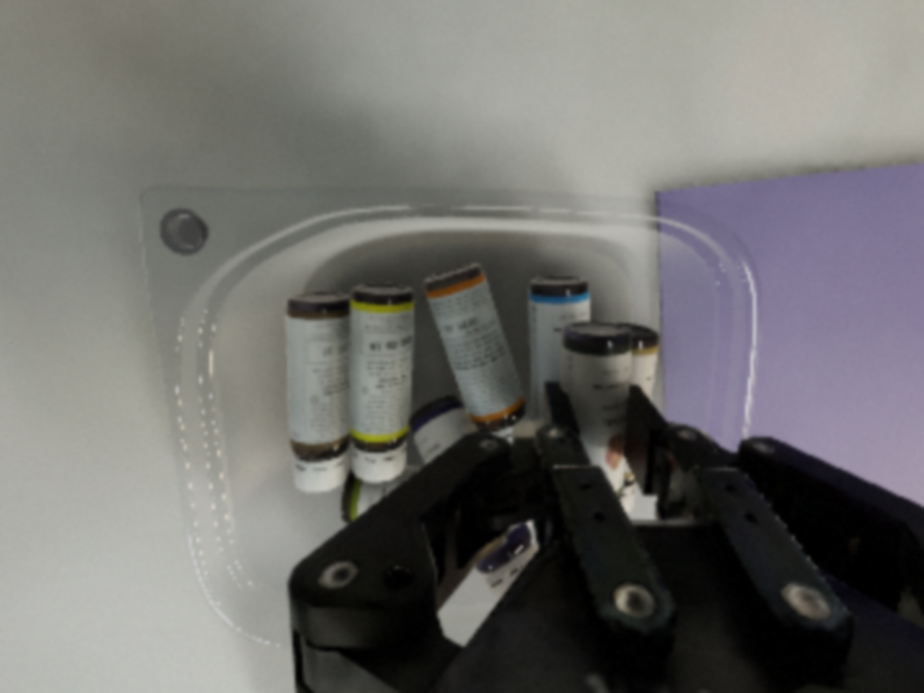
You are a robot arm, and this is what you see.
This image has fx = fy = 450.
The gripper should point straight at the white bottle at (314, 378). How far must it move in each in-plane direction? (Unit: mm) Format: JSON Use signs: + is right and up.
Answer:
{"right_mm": -103, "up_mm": 10}
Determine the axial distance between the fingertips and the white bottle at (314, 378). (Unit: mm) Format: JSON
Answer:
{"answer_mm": 7}
